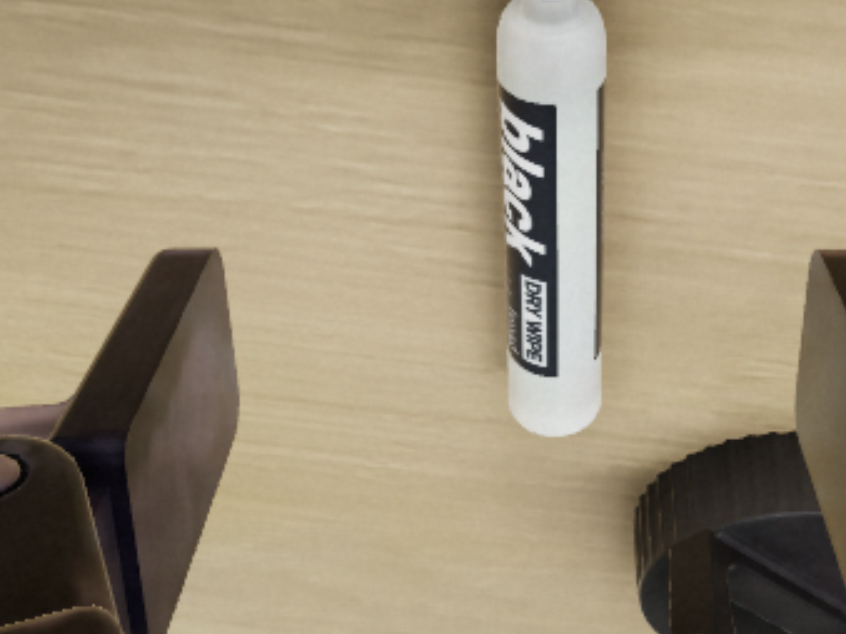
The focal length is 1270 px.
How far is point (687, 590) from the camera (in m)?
0.257
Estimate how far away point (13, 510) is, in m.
0.085
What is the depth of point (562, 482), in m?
0.289
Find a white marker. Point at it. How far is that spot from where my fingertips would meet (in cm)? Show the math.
Where the fingertips would meet: pixel (517, 309), depth ≈ 13.9 cm
White marker: pixel (565, 156), depth ≈ 19.8 cm
Forward = object depth − fingertip depth = 19.8 − 13.9 = 5.9 cm
Right of the fingertips ≈ 0.7 cm
Down from the fingertips ≈ -1.9 cm
Total distance = √(forward² + right² + down²) = √(5.9² + 0.7² + (-1.9)²) = 6.2 cm
